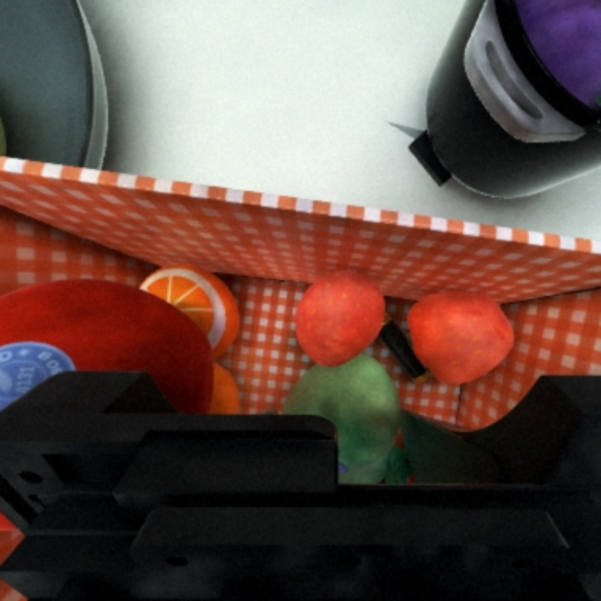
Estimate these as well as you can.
(1) To pick up the toy strawberry at (x=453, y=343), how wide is it across?
Solution: Around 49 mm across.
(2) What's the grasp width for the red toy fruit at (x=345, y=299)?
Solution: 54 mm, roughly.
(3) Not the pixel distance, the real one: how far is the red toy fruit at (x=345, y=299) from the toy strawberry at (x=453, y=343)?
Solution: It's about 60 mm.
(4) How far from the camera would you say the toy strawberry at (x=453, y=343) is?
Solution: 130 mm from the camera.
